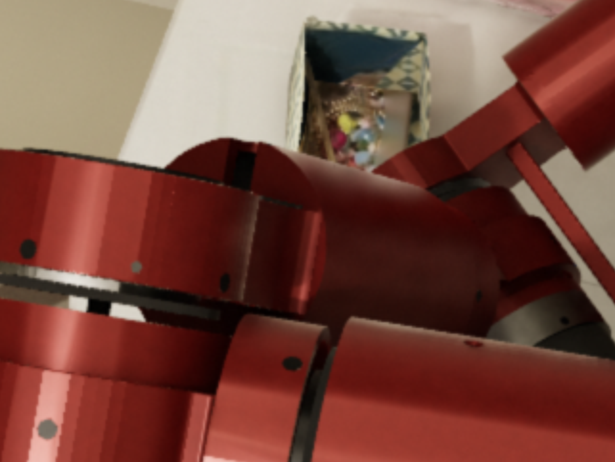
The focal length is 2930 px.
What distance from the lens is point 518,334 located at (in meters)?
1.234

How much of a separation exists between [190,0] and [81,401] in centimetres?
71.1

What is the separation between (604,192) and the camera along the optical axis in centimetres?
159.4

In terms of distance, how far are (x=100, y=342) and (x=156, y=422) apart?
0.107 feet

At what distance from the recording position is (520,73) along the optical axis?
1277mm

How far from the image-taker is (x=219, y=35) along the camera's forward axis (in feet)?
5.394

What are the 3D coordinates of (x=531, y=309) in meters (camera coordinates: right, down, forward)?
(0.095, 0.033, 1.239)

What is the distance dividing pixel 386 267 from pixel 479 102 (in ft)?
1.708

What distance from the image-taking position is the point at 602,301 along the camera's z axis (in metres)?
1.558

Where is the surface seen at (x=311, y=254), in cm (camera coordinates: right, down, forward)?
(0.1, 0.8, 107.5)

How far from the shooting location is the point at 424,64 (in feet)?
5.155

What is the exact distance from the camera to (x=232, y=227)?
3.284 feet

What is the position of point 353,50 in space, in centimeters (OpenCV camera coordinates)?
(2.5, -9.8, 159.0)

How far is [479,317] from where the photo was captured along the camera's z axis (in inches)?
47.26

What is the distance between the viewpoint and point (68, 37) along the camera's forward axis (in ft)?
8.312
